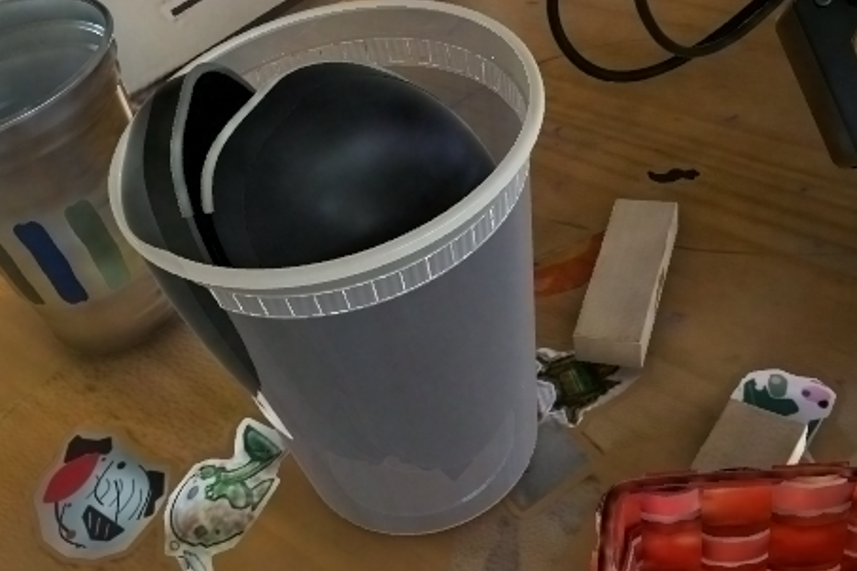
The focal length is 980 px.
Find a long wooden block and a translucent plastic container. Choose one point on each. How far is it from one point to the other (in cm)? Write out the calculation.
Long wooden block: at (634, 271), depth ≈ 36.8 cm
Translucent plastic container: at (388, 450), depth ≈ 28.6 cm
Offset in the image plane ≈ 10.9 cm
Depth offset = 36.8 - 28.6 = 8.2 cm
Distance = sqrt(offset in the image plane^2 + depth offset^2) = sqrt(10.9^2 + 8.2^2) = 13.6 cm
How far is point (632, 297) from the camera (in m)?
0.36
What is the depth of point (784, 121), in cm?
42.8
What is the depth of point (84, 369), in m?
0.42
